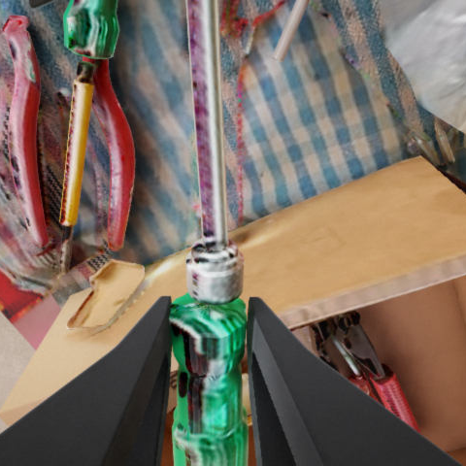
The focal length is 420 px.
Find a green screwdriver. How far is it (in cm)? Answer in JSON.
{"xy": [204, 316], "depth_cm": 10.1}
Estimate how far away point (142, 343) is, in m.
0.083
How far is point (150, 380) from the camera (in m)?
0.081
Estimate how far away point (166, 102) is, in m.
0.202
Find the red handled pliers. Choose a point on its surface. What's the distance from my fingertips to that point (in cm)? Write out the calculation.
Where the fingertips would meet: at (209, 313), depth ≈ 11.8 cm
Red handled pliers: at (32, 197), depth ≈ 21.4 cm
Forward = object depth - fingertip depth = 21.4 - 11.8 = 9.6 cm
Right of the fingertips ≈ -9.0 cm
Down from the fingertips ≈ -4.1 cm
Total distance = √(forward² + right² + down²) = √(9.6² + (-9.0)² + (-4.1)²) = 13.8 cm
